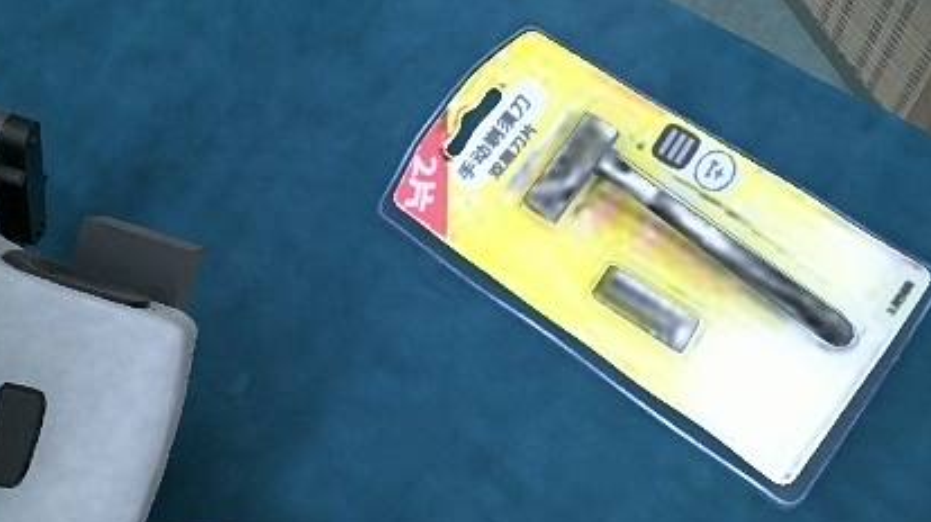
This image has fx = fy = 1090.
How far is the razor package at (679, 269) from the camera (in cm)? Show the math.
Physical size ≈ 19.8 cm
Endpoints: (437, 108), (872, 398)
Size in the image = √((872 − 437)² + (398 − 108)²) = 523 px
Depth = focal length × physical size ÷ size in the image = 1090 × 19.8 ÷ 523 = 41.3 cm
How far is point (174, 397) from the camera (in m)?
0.237
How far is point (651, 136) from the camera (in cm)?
42.3
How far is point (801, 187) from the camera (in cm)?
41.1
